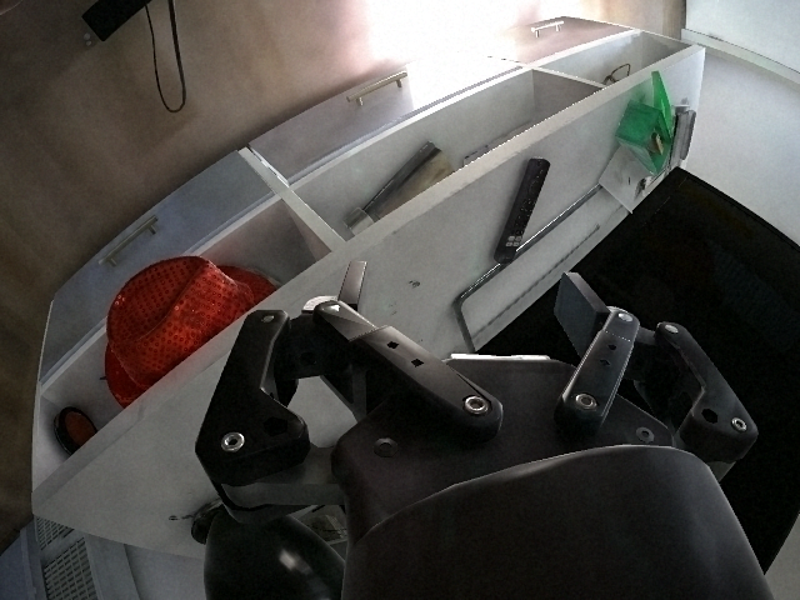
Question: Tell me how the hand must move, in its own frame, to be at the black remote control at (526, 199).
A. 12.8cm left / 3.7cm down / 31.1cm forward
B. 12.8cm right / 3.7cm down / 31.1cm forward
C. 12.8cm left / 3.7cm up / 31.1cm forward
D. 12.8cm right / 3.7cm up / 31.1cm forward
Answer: B. 12.8cm right / 3.7cm down / 31.1cm forward

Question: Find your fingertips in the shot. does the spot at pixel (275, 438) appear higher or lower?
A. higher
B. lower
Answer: B. lower

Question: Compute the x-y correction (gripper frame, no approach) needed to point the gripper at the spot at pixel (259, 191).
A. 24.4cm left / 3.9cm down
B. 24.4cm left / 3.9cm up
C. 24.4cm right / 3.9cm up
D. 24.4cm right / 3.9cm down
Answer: A. 24.4cm left / 3.9cm down

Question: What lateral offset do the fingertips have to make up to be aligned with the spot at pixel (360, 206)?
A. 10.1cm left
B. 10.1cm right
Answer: A. 10.1cm left

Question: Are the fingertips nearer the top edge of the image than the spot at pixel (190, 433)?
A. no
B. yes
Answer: B. yes

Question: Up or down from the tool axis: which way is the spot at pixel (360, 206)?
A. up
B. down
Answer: B. down

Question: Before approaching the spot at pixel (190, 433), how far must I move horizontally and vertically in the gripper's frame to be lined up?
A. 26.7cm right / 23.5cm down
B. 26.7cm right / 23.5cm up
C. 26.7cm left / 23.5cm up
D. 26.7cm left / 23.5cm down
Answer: D. 26.7cm left / 23.5cm down

